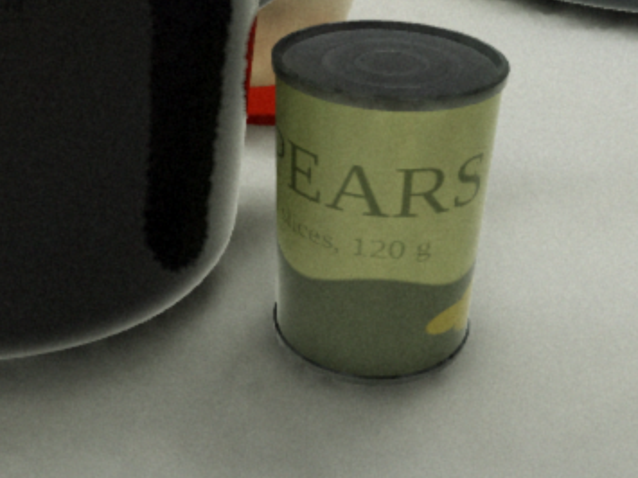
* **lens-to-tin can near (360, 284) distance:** 5.8 inches.
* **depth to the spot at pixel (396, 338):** 6.1 inches.
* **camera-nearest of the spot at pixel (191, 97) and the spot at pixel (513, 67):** The spot at pixel (191, 97).
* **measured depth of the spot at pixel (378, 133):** 5.2 inches.
